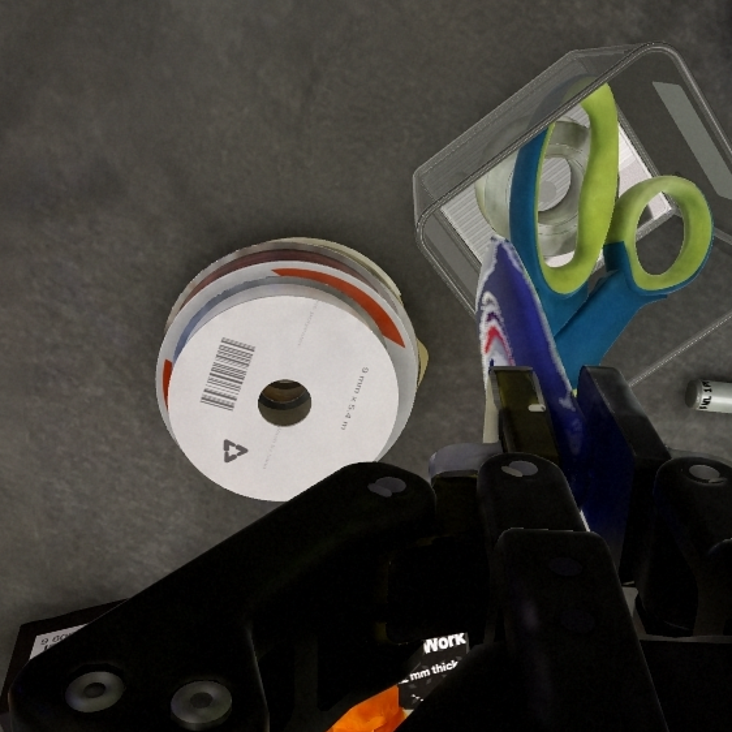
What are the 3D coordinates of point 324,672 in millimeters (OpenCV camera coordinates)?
(-5, 39, 121)

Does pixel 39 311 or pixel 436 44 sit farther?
pixel 39 311

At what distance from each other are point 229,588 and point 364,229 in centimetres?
29.4

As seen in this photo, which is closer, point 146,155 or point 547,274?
point 547,274

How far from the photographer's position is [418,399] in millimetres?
417

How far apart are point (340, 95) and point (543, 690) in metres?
0.309

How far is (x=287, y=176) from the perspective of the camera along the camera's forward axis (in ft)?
1.213

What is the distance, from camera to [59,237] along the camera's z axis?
368 millimetres

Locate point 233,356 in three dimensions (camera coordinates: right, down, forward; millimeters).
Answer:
(-46, -3, 327)

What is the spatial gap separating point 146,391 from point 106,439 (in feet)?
0.098

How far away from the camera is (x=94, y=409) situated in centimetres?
40.2

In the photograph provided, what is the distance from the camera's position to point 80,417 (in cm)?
40.3

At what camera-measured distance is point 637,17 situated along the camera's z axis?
1.172 ft

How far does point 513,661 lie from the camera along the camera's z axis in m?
0.088

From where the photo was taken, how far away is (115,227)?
1.205 ft

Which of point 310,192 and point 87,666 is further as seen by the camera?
point 310,192

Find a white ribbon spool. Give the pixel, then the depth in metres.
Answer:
(289, 326), 0.325 metres

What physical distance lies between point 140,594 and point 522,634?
3.9cm
